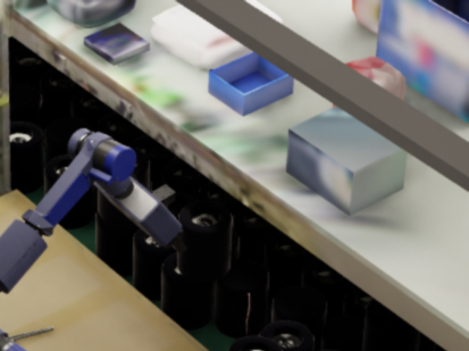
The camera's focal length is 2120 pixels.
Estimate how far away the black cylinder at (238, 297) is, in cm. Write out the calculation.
Real span ~ 8.8 cm
Endpoints: (214, 297), (267, 299)
Span in pixels = sqrt((267 - 214)**2 + (299 - 297)**2) = 53 px
Depth = focal length * real span / span in pixels = 2120 * 8.8 / 53 = 352.0 cm
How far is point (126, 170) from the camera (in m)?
3.162
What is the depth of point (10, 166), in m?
3.817
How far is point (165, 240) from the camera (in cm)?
331.5
